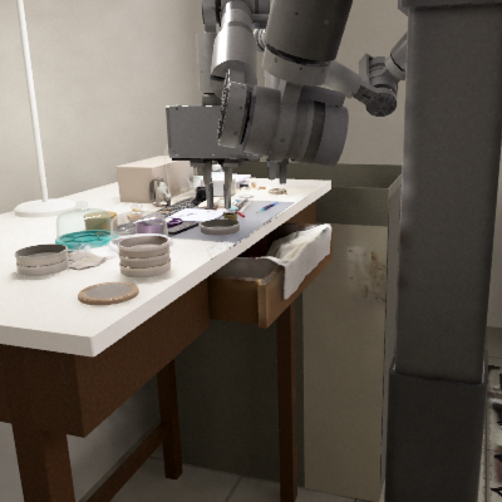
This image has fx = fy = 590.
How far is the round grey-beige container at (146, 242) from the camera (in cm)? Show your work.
Physical span ≈ 6.6 cm
Edge pixels: (117, 246), (169, 246)
Span in the image = 169 − 117 = 52 px
Depth = focal length × physical span / span in the image = 590 × 6.6 / 52 = 74.9 cm
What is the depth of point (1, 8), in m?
1.383
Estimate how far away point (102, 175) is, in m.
1.796
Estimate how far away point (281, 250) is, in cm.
109.3
